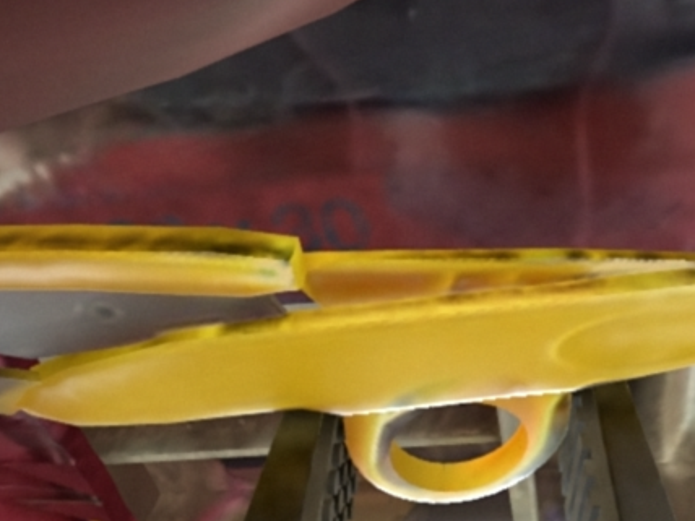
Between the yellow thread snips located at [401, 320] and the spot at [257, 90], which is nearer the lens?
yellow thread snips located at [401, 320]
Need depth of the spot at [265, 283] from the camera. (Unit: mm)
74
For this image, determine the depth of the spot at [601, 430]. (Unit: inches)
3.3
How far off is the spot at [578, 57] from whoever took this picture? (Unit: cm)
8.7
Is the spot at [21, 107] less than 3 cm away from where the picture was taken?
Yes
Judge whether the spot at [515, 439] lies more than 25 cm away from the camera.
No
